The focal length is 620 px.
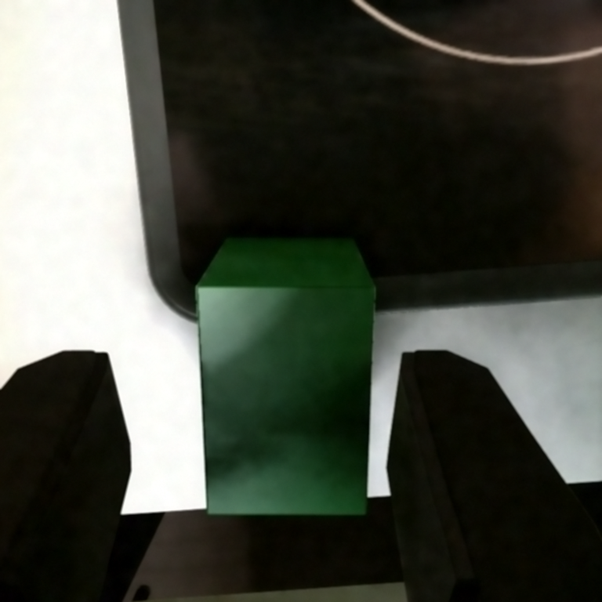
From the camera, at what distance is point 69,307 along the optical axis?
13.1 cm

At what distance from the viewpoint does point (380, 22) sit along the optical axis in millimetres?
119

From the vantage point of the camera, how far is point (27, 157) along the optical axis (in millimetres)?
127

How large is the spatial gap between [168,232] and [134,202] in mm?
10

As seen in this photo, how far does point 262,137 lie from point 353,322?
5.1 cm

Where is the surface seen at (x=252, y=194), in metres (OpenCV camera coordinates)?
(-0.010, -0.021, 0.123)

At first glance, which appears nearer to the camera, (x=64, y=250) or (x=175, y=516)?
(x=64, y=250)

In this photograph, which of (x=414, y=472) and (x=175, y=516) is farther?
(x=175, y=516)

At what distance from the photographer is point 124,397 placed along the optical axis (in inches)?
5.27

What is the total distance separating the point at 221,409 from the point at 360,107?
0.215 ft

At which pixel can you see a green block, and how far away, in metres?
(281,305), 0.088 metres

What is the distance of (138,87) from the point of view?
0.122 m

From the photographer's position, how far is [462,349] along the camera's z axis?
0.132 metres

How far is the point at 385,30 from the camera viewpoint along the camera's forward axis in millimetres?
119

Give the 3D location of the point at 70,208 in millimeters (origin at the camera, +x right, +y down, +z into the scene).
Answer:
(-48, -19, 128)

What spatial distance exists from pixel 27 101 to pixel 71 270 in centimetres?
3.5

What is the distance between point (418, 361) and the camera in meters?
0.086

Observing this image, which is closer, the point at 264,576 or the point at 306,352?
the point at 306,352
